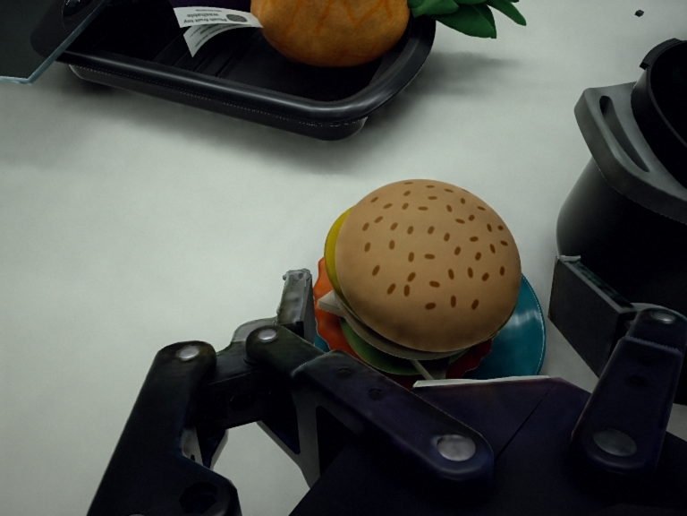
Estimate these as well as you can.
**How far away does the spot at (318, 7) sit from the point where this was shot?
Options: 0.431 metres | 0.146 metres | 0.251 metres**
0.251 metres

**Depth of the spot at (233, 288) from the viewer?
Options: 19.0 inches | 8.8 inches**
8.8 inches

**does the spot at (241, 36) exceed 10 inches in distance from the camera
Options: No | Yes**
Yes

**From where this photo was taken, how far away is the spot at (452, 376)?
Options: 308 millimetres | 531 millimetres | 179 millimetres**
179 millimetres

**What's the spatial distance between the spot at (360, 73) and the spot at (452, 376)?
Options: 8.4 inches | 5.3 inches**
8.4 inches

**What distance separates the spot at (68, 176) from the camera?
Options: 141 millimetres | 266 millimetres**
266 millimetres

